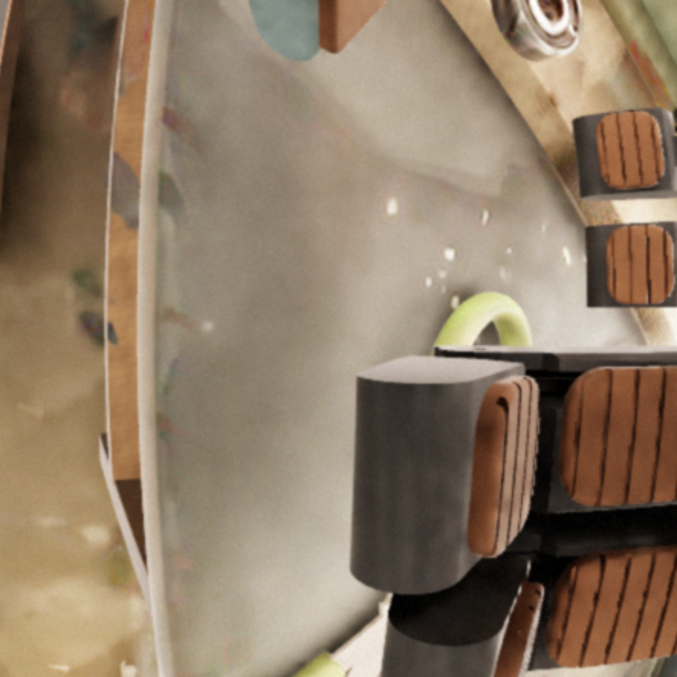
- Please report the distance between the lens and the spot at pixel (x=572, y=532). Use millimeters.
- 69mm
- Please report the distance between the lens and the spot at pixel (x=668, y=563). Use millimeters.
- 63mm
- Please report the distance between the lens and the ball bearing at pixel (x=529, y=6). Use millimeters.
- 138mm
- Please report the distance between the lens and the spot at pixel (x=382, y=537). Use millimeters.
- 48mm
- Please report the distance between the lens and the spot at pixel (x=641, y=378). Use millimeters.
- 63mm
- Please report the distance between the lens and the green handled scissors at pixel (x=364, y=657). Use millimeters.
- 176mm
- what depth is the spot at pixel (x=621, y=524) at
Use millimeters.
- 71mm
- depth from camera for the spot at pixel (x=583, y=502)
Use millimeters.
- 65mm
